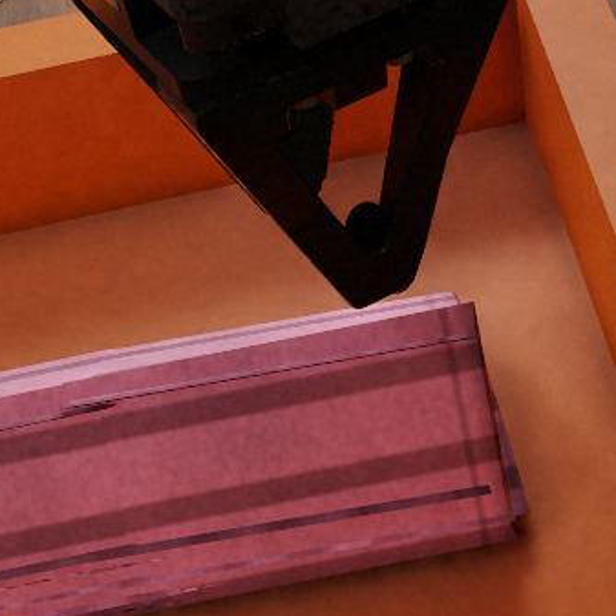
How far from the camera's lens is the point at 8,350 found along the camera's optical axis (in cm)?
60.0

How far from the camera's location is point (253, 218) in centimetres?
62.1

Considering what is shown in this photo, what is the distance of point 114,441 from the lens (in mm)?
505

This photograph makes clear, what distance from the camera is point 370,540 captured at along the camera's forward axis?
20.48 inches

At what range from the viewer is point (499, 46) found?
1.994 feet

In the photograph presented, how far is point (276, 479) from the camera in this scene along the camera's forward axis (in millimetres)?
512

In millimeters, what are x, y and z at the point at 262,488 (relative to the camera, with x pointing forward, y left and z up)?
(513, 11, -45)

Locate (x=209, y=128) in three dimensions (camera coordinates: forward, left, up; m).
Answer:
(0.379, 0.018, 0.033)

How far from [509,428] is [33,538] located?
0.132 meters

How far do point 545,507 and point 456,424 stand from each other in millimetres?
46

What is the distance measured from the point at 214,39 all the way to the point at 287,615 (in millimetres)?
207

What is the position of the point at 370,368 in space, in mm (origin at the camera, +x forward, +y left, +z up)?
(500, -15, -15)

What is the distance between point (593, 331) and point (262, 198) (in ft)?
0.642

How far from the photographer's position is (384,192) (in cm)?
43.0

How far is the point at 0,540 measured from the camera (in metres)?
0.515

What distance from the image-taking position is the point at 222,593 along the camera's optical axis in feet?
1.728
